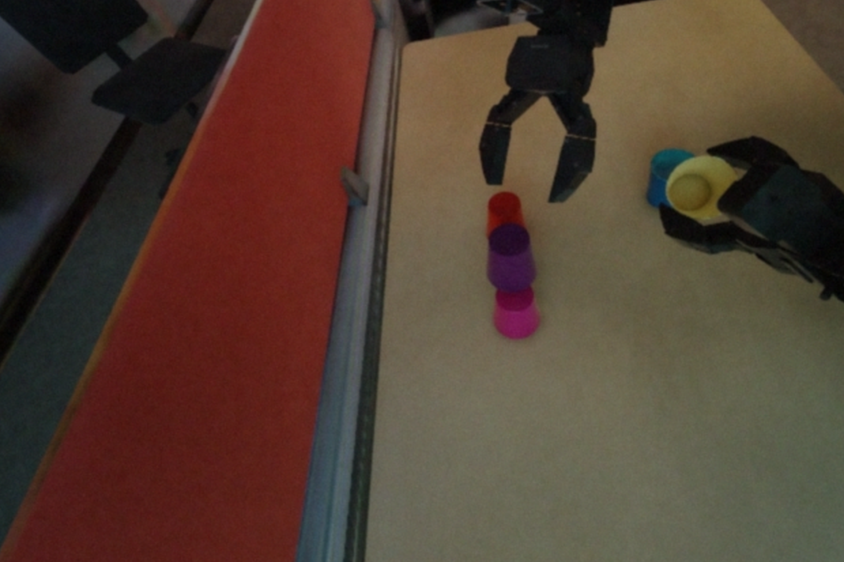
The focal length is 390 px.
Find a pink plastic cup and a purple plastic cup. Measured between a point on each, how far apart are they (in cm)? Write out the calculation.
Pink plastic cup: at (513, 316), depth: about 55.9 cm
Purple plastic cup: at (519, 271), depth: about 52.9 cm
Gap in the image plane: about 6.6 cm
Depth gap = 55.9 - 52.9 = 3.0 cm
Total distance = sqrt(gap in the image plane^2 + depth gap^2) = sqrt(6.6^2 + 3.0^2) = 7.2 cm
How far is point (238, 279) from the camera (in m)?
0.402
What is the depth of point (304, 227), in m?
0.547
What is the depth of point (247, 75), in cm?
45.5
